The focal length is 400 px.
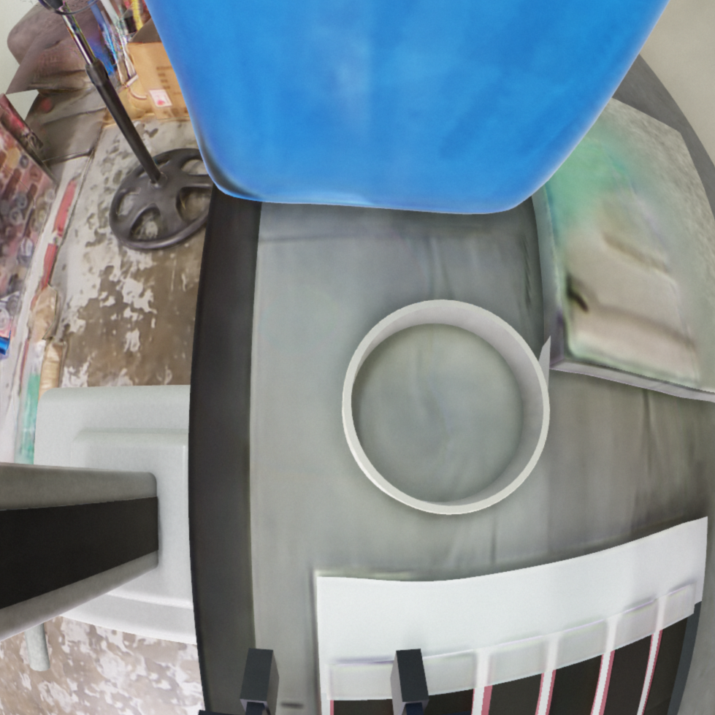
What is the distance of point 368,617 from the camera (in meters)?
0.14

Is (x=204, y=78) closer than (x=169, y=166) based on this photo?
Yes

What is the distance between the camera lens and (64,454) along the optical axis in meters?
0.61

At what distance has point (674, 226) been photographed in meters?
0.18

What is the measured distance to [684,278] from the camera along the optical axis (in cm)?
17.2

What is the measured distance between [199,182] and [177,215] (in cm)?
13.3

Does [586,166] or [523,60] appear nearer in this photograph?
[523,60]

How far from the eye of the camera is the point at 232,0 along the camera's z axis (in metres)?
0.07

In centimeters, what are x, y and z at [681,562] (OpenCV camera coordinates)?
(17.6, 10.3, 14.4)

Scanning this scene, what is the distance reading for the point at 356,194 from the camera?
168 millimetres

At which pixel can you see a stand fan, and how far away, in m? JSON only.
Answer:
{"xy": [162, 197], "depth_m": 1.073}

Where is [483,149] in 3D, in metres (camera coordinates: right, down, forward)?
(0.047, -0.078, 0.131)

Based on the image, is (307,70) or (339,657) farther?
(339,657)

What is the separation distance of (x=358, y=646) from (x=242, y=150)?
0.20 metres

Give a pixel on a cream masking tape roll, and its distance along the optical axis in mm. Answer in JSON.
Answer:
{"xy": [435, 312], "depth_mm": 164}

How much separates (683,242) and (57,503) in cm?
57.6

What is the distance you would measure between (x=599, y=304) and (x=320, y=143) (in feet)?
0.46

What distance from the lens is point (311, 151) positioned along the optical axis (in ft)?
0.46

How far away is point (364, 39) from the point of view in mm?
89

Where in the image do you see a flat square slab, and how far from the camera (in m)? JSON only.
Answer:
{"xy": [666, 276], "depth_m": 0.171}
